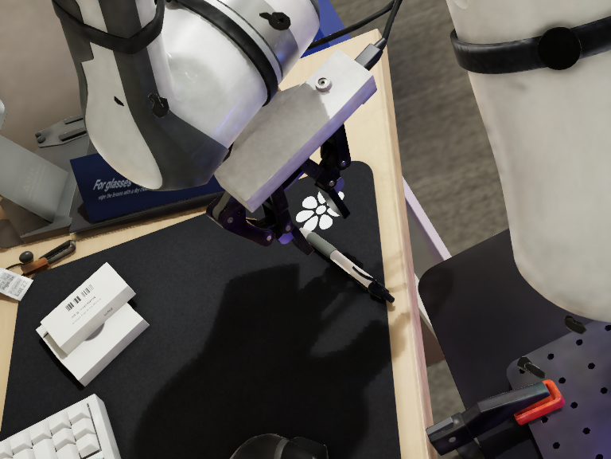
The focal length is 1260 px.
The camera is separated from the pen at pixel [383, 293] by 108 cm.
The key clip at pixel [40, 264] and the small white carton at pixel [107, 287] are 14 cm apart.
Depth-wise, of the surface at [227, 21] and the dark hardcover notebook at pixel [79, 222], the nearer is the surface at [227, 21].
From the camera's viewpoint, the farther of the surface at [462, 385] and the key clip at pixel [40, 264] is the key clip at pixel [40, 264].
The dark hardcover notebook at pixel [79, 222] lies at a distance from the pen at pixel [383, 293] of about 40 cm.
